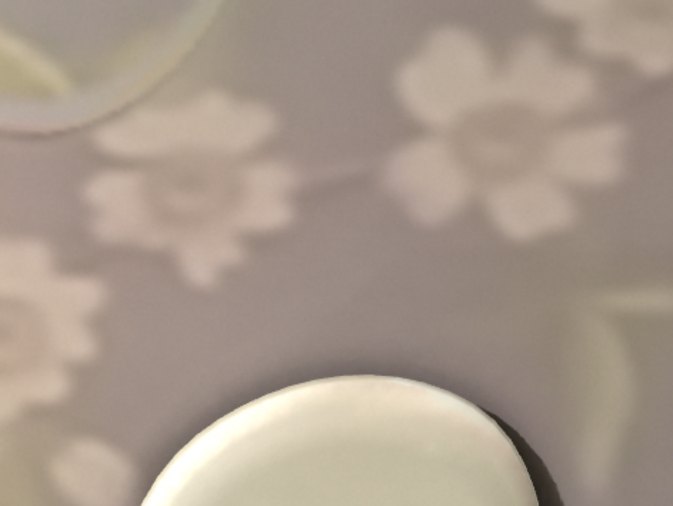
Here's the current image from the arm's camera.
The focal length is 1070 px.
(1) At what distance from the camera does the surface at (625, 308) appear?
a: 13 centimetres
b: 21 centimetres
c: 35 centimetres
Solution: a
(2) I want to know how far the surface at (337, 250) is from the camera.
a: 3 centimetres
b: 2 centimetres
c: 13 centimetres
d: 6 centimetres
Solution: c
(3) Range to the surface at (70, 156)?
a: 13 centimetres
b: 19 centimetres
c: 26 centimetres
d: 9 centimetres
Solution: a
(4) Length of the straight line joining the surface at (625, 308) and the surface at (56, 53)?
a: 8 centimetres
b: 14 centimetres
Solution: a
(5) From the camera, how far is the surface at (343, 376)?
a: 13 centimetres
b: 24 centimetres
Solution: a
(6) If I'm looking through this camera, how far away is the surface at (45, 156)?
a: 8 centimetres
b: 13 centimetres
c: 23 centimetres
Solution: b
(7) What's the camera's distance to the surface at (393, 366)?
a: 20 centimetres
b: 31 centimetres
c: 9 centimetres
d: 13 centimetres
Solution: d
